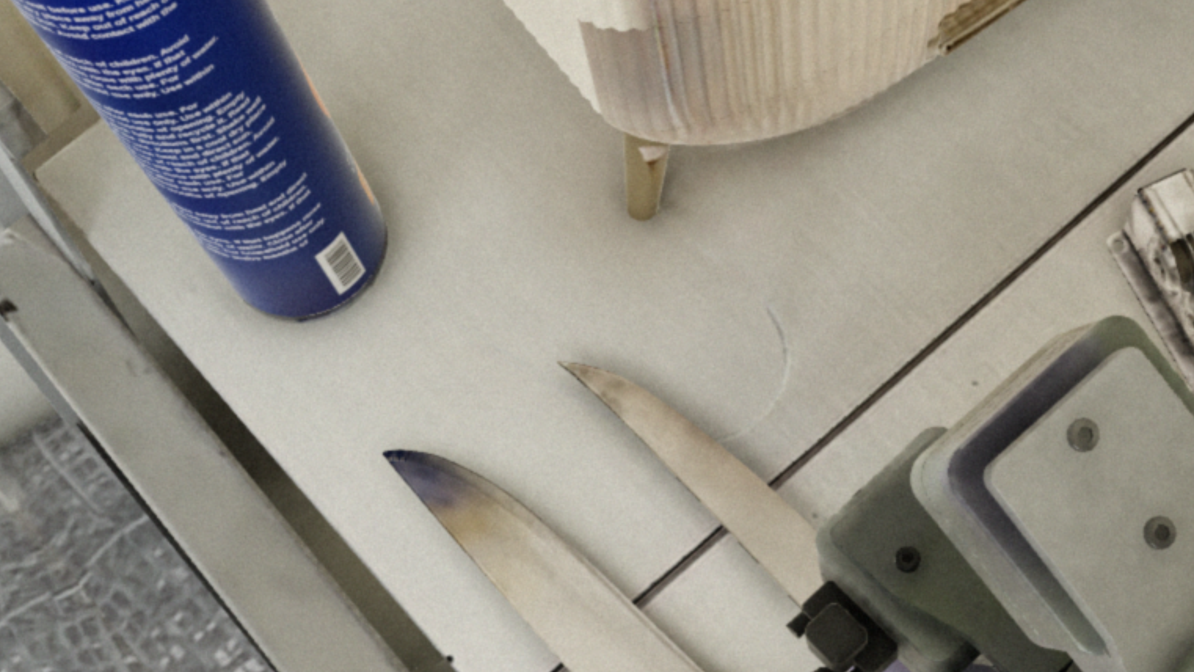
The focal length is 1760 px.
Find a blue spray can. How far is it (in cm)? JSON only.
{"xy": [228, 179], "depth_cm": 51.0}
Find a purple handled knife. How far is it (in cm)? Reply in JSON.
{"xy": [681, 448], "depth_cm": 55.7}
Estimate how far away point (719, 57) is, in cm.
49.4
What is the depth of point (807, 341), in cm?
57.8
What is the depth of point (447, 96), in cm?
62.0
